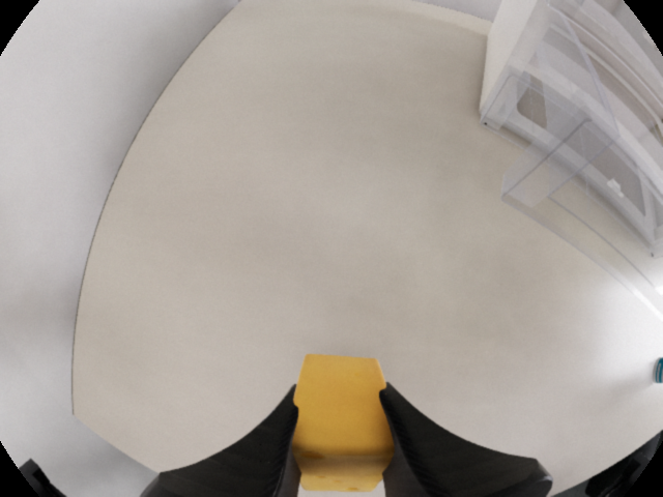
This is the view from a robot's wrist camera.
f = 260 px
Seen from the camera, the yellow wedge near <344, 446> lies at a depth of 2.2 in.
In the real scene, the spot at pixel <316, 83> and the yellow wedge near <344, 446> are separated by 11.3 in, point to point.
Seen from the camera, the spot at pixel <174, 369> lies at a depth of 6.6 in.
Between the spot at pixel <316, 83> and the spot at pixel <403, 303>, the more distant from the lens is the spot at pixel <316, 83>.
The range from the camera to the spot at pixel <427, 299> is 6.9 in.
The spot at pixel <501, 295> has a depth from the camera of 6.8 in.
